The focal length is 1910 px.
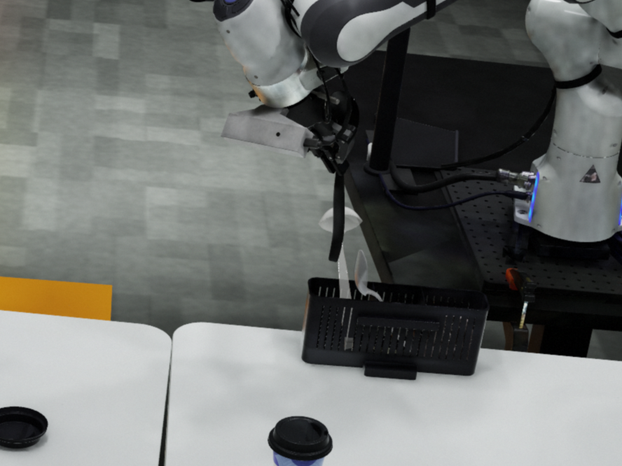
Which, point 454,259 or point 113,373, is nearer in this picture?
point 113,373

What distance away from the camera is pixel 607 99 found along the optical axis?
2955 mm

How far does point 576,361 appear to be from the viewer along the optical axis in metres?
2.867

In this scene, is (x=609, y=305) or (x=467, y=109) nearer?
(x=609, y=305)

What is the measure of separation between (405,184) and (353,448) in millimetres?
752

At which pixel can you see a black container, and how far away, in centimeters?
[325, 310], 271.7 centimeters

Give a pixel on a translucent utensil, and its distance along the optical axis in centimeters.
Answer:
(358, 276), 268.0 centimeters

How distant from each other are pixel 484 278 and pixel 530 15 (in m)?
0.411

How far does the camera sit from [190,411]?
2.599 meters

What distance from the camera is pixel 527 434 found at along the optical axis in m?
2.658

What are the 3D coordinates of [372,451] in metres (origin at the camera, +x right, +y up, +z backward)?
(0.083, -0.294, -2.566)

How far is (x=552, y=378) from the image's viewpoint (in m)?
2.811

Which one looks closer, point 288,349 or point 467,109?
point 288,349

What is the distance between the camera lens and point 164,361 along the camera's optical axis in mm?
2717

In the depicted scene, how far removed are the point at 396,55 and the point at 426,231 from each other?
31.0 centimetres

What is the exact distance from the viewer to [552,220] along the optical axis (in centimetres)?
302.9

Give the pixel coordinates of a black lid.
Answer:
[29,422]

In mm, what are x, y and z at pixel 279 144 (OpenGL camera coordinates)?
(-42, 116, -2502)

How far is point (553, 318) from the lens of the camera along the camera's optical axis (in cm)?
294.1

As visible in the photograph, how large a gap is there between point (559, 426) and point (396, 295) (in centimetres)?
30.3
